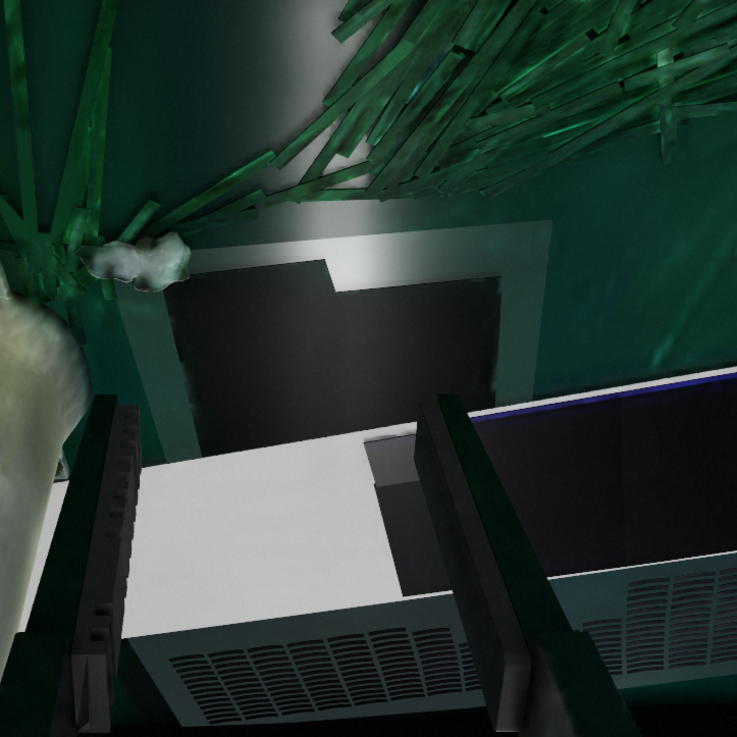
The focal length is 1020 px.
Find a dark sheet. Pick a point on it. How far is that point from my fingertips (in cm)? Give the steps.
Where the fingertips would meet: pixel (276, 430), depth ≈ 16.5 cm
Dark sheet: pixel (218, 392), depth ≈ 32.0 cm
Ahead = object depth − fingertip depth = 32.0 − 16.5 = 15.5 cm
Right of the fingertips ≈ -1.0 cm
Down from the fingertips ≈ 1.6 cm
Total distance = √(ahead² + right² + down²) = √(15.5² + (-1.0)² + 1.6²) = 15.6 cm
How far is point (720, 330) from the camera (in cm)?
30.4
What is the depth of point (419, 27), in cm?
23.3
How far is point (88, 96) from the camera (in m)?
0.245
